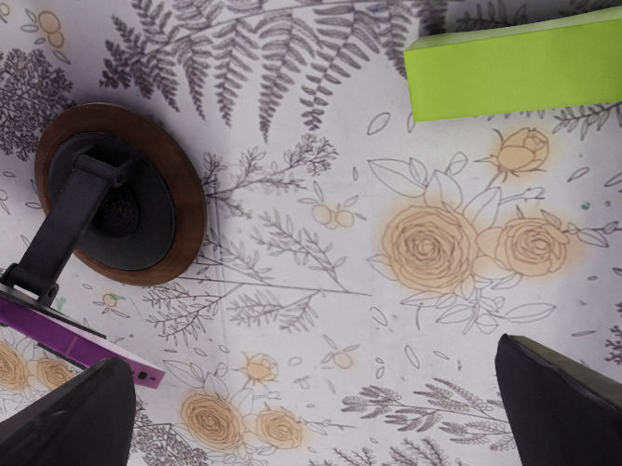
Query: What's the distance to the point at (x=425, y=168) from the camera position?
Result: roughly 0.271 m
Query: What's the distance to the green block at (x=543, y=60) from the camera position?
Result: roughly 0.214 m
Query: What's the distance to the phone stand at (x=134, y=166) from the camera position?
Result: roughly 0.306 m
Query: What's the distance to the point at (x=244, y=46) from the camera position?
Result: roughly 0.274 m
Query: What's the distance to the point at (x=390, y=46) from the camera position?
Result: roughly 0.254 m
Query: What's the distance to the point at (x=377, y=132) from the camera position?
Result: roughly 0.271 m
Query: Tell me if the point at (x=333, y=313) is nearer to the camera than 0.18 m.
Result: no
